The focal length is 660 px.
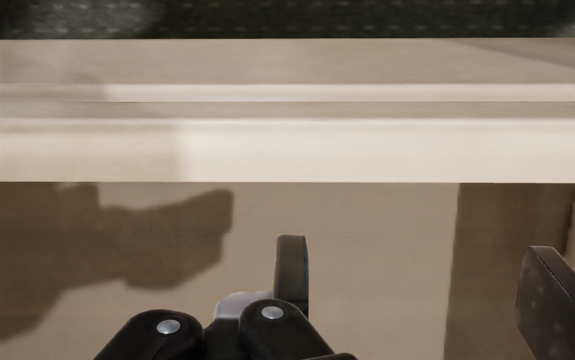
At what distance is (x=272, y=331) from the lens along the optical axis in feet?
0.379

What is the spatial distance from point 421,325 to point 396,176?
0.175 meters

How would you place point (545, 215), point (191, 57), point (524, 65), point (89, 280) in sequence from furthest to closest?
point (89, 280) → point (545, 215) → point (191, 57) → point (524, 65)

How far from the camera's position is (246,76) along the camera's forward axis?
0.241 meters

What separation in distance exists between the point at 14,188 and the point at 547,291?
0.260 m

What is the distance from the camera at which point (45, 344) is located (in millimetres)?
356

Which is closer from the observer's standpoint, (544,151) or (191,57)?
(544,151)

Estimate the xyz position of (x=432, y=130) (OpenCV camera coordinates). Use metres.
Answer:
(0.041, -0.014, 0.187)

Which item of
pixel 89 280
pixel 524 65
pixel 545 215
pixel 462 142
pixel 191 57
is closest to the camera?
pixel 462 142

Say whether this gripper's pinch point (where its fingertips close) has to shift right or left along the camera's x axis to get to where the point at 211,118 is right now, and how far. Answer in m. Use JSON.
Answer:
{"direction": "left", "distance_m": 0.054}

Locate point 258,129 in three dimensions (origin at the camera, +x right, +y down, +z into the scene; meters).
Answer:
(-0.008, -0.015, 0.189)

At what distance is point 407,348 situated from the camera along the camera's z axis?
351mm

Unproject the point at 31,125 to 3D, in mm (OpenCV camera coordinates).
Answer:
(-74, -16, 190)

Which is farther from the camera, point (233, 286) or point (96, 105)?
point (233, 286)

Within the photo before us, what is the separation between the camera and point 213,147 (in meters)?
0.191

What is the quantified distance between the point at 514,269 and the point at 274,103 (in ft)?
0.608

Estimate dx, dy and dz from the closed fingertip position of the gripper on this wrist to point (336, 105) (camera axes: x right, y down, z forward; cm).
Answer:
(-1.7, -4.6, 3.2)

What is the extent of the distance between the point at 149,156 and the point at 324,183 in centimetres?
13.7

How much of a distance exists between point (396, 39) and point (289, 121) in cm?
14.1

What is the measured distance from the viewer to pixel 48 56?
0.919 ft

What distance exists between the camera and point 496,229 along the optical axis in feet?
1.062

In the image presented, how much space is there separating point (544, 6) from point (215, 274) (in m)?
0.516

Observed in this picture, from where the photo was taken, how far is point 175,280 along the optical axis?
1.114ft

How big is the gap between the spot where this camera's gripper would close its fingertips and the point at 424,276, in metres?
0.169

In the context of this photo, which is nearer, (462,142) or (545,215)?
(462,142)

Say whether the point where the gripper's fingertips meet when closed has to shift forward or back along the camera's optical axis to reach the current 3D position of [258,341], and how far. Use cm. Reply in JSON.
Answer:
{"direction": "back", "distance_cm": 5.9}

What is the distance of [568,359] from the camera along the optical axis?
13.7cm
